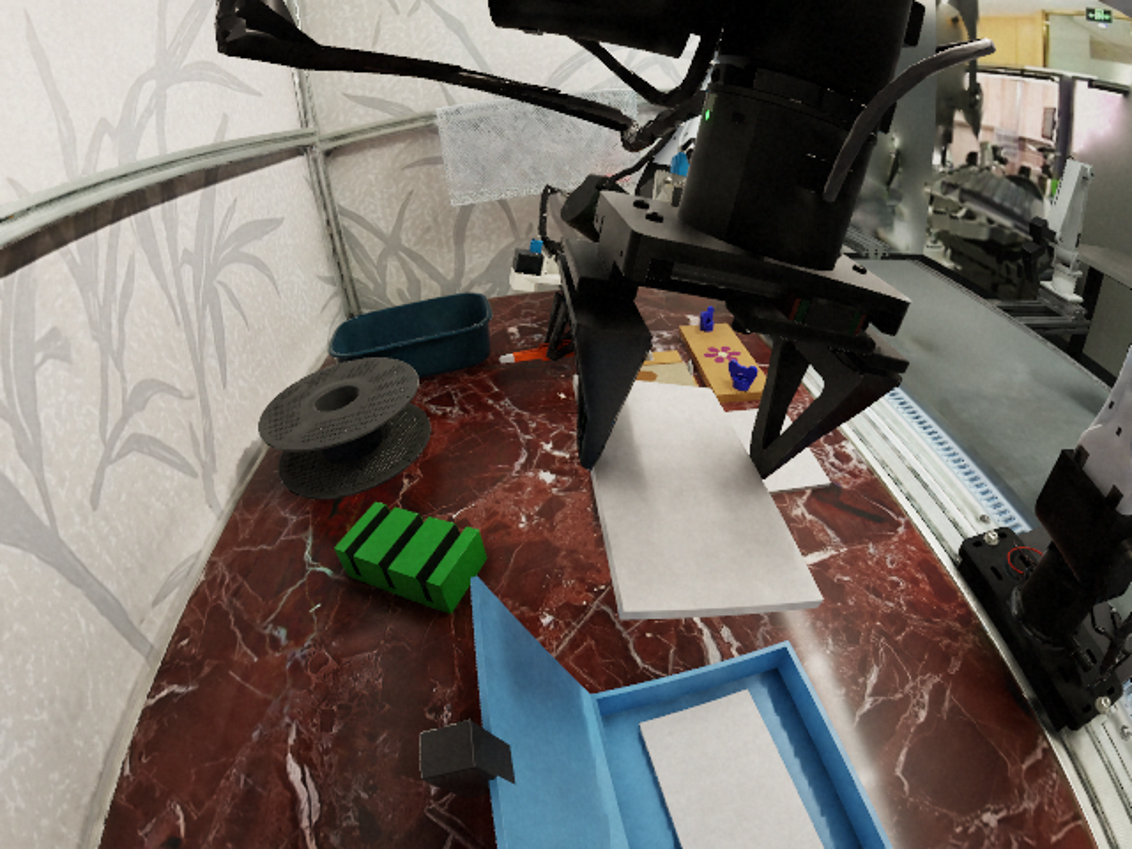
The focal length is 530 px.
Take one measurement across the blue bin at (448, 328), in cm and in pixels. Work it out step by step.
Real span ≈ 21.8 cm
Edges: (334, 357), (488, 325)
Span in the image = √((488 − 334)² + (357 − 325)²) = 157 px
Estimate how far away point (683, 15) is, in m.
0.110
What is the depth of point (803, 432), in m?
0.192
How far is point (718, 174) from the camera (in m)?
0.139
